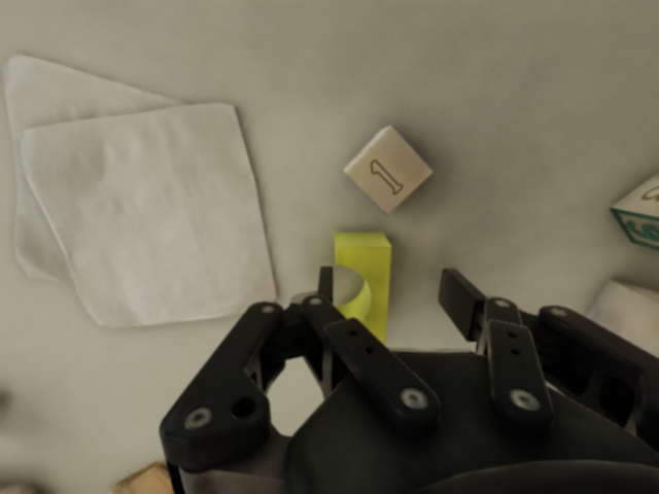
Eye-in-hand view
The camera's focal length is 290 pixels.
- TCP correction for the white napkin @ column 166, row 202 (inches; positive means right and down): [-5.0, -1.7]
- fingertip plane to point column 507, row 15 (inches): 0.6
- the white napkin @ column 166, row 202 forward distance from tips along the gripper's axis (inches): 0.4
